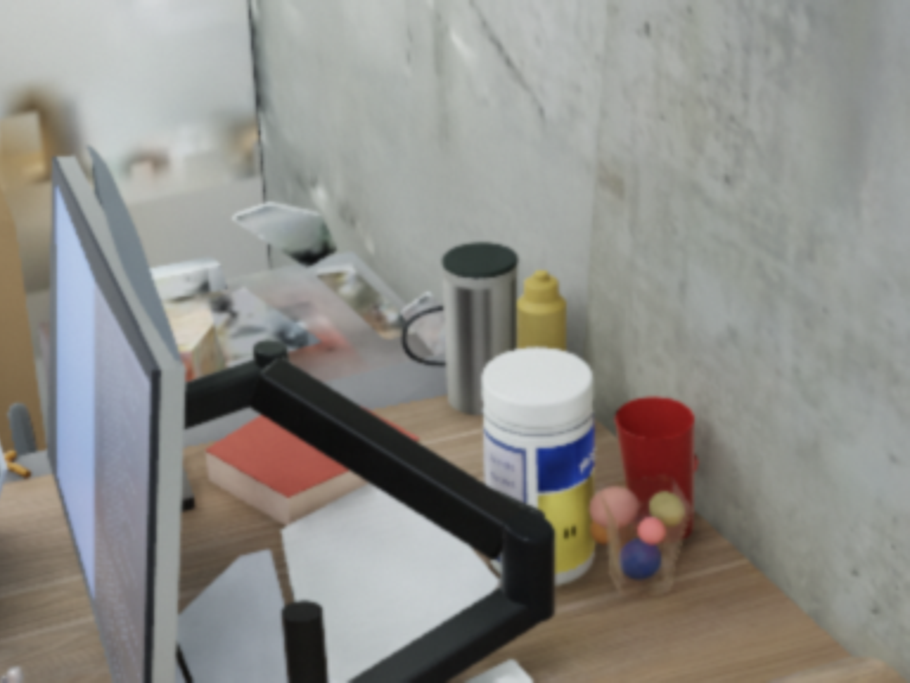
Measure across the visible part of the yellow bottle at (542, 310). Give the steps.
Physical span ≈ 5.5 cm
Endpoints: (516, 310), (566, 310)
Span in the image = 566 − 516 = 50 px
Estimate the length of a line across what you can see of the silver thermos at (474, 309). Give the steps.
Physical span ≈ 15.9 cm
Endpoints: (445, 366), (507, 246)
Span in the image = √((507 − 445)² + (366 − 246)²) = 135 px
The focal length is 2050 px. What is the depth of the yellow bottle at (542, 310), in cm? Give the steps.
Depth = focal length × physical span ÷ span in the image = 2050 × 5.5 ÷ 50 = 225.5 cm
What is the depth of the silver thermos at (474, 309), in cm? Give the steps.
Depth = focal length × physical span ÷ span in the image = 2050 × 15.9 ÷ 135 = 241.4 cm
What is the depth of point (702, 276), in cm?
208.2
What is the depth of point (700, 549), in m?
2.113
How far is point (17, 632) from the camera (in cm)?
206.2
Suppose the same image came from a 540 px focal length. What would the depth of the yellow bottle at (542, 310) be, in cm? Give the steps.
Depth = focal length × physical span ÷ span in the image = 540 × 5.5 ÷ 50 = 59.4 cm
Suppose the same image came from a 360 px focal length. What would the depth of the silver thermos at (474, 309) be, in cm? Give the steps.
Depth = focal length × physical span ÷ span in the image = 360 × 15.9 ÷ 135 = 42.4 cm
